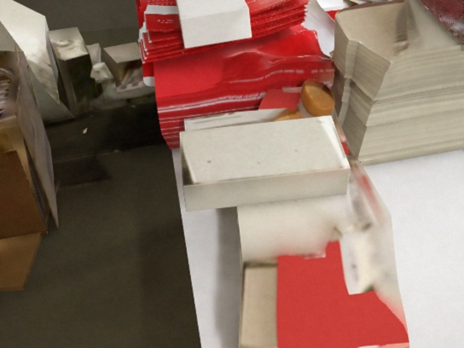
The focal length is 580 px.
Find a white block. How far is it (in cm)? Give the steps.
Pixel: (205, 159)
Endpoints: (181, 172), (345, 154)
Size in the image = √((345 - 181)² + (172 - 154)²) = 165 px
Actual size ≈ 22.9 cm
Distance = focal length × actual size / size in the image = 580 × 22.9 / 165 = 80.5 cm
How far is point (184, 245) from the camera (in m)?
2.020
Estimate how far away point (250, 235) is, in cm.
78.5
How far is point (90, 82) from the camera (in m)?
2.555
